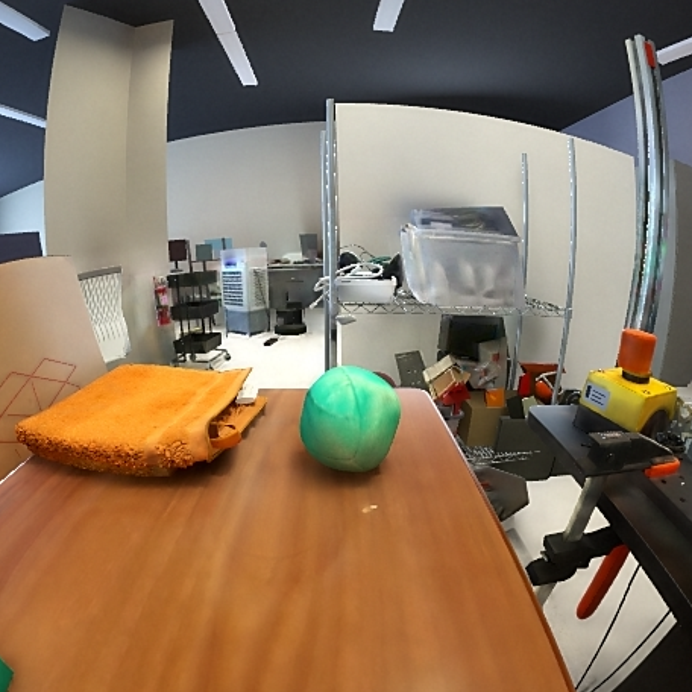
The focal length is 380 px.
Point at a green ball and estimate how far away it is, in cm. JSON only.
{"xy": [352, 422], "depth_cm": 21.0}
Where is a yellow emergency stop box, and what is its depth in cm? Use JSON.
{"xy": [609, 392], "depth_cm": 26.0}
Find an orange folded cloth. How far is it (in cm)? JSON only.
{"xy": [147, 442], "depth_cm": 21.7}
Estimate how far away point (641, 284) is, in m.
0.308
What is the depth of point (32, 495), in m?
0.201
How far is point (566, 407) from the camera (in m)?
0.347
